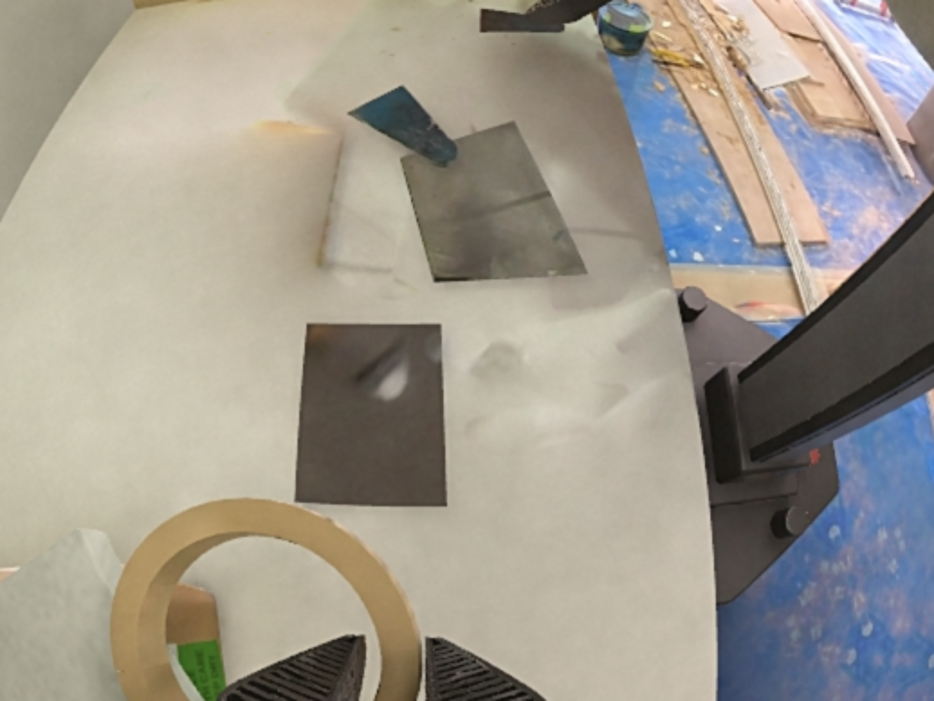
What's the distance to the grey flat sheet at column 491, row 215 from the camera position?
35.9cm
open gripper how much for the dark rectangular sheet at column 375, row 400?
8.2cm
